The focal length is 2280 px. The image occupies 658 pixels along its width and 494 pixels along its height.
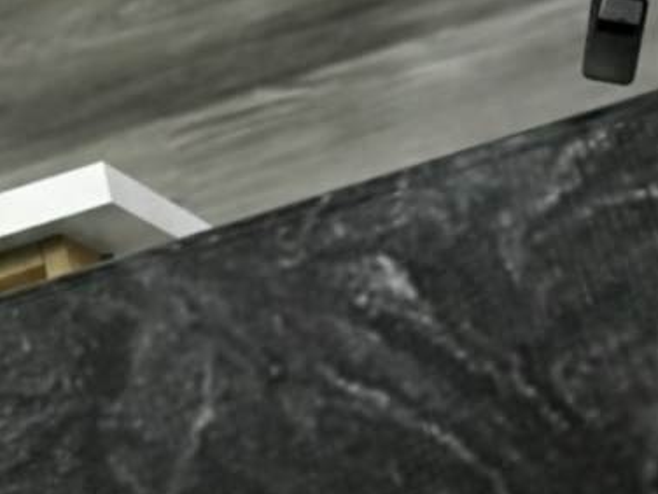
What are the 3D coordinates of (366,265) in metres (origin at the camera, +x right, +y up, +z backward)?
(0.014, -0.007, -0.875)

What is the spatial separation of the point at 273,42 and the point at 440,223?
99.5cm

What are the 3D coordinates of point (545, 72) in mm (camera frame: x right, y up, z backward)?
(170, 137, -1785)

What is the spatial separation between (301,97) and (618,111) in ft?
3.23

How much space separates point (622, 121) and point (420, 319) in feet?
0.35

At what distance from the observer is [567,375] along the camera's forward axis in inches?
33.34

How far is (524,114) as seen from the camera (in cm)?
178.3

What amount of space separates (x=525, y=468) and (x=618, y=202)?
10.6 centimetres

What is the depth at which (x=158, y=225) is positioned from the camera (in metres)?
1.02

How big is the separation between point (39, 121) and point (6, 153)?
0.125ft

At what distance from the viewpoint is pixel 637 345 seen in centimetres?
84.2

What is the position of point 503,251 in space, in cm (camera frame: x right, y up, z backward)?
(6.6, -0.2, -86.2)

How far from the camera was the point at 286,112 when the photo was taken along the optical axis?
183.5 centimetres

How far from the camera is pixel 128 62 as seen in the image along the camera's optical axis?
6.165 feet

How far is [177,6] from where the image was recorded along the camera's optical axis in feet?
6.16

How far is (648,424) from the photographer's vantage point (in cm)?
83.6

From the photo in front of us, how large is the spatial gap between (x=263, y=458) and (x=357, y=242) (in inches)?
3.54

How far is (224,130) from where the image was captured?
1.85m
